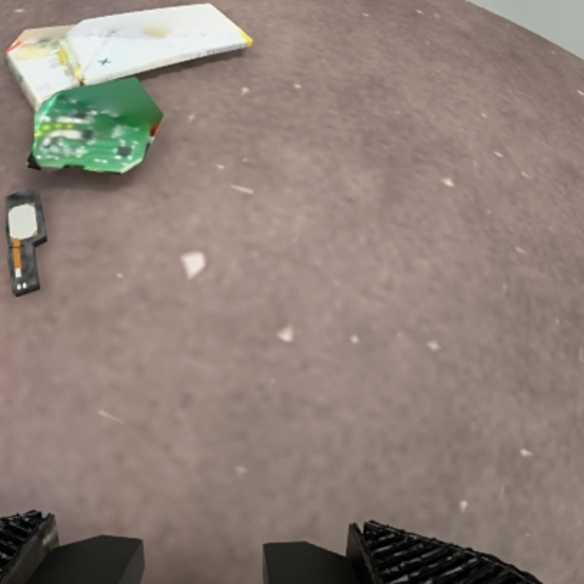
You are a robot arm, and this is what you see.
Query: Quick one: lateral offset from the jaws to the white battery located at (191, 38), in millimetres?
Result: With respect to the gripper tips, the lateral displacement of the white battery located at (191, 38) is 18 millimetres to the left.
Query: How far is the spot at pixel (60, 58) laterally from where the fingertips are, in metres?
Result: Seen from the wrist camera, the spot at pixel (60, 58) is offset from the fingertips by 0.087 metres to the left.
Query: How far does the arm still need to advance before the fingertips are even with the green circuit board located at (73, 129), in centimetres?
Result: The remaining forward travel before the fingers are even with the green circuit board located at (73, 129) is 8.8 centimetres.
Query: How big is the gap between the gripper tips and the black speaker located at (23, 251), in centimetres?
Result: Measured at the fingertips, my distance to the black speaker located at (23, 251) is 12.3 centimetres.
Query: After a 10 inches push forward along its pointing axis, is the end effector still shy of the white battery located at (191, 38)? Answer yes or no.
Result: No
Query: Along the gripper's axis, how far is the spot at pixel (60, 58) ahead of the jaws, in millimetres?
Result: Projected onto the approach axis, the distance from the fingertips to the spot at pixel (60, 58) comes to 124 millimetres.
